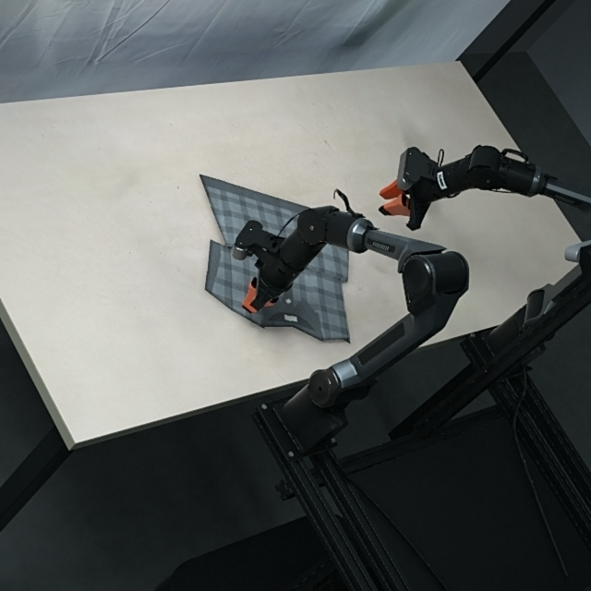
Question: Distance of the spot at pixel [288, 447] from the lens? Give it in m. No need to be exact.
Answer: 2.5 m

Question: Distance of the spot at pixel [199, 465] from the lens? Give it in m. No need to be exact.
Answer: 3.4 m

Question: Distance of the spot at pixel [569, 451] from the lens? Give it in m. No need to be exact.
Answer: 2.9 m

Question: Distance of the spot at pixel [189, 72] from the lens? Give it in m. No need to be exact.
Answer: 3.1 m

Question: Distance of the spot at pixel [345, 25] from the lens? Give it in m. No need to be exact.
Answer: 3.3 m

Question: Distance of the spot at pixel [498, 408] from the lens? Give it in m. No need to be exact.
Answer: 2.9 m

